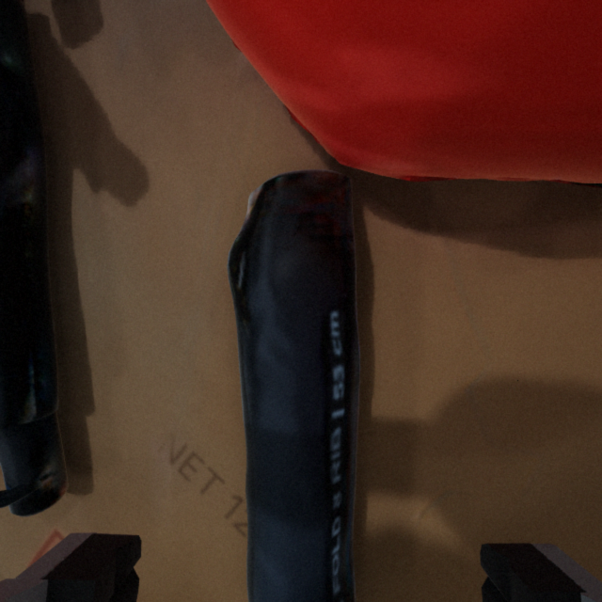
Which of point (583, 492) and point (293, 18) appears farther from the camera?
point (583, 492)

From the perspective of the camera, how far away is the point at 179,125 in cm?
19.2

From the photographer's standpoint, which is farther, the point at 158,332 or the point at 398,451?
the point at 158,332

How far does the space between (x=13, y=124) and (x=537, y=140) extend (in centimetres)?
24.5

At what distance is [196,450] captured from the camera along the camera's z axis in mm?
208

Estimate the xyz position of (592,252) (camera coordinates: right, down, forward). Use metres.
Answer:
(0.131, -0.022, 0.149)

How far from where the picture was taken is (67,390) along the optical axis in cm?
22.9

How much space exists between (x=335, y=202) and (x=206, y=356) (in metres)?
0.12

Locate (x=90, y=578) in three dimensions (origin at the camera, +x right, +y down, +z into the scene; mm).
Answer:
(-38, 50, 59)

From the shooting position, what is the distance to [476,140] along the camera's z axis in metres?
0.08

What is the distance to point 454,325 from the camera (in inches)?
6.52

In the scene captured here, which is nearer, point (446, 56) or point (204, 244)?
point (446, 56)

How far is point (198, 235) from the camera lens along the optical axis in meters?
0.20

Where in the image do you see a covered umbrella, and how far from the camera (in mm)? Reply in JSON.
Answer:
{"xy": [306, 443], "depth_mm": 140}

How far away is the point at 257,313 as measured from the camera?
13.6 cm

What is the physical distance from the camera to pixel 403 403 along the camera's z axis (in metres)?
0.17

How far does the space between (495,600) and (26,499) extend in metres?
0.25

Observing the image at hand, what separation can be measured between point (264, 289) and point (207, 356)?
0.09 metres
